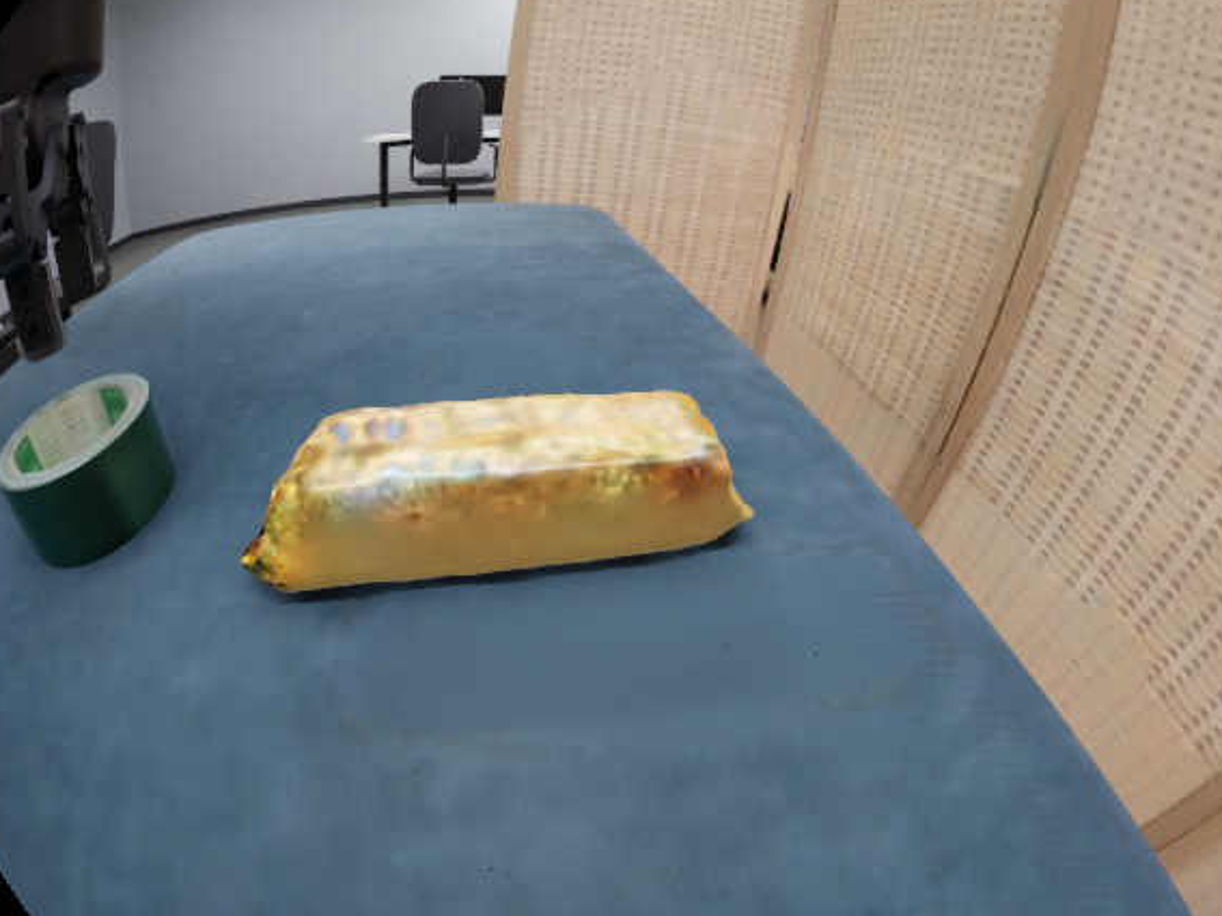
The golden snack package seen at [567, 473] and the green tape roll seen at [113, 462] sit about 20.1cm from each other.
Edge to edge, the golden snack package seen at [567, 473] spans 6.3cm.
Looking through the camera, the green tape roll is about 14.2cm away.
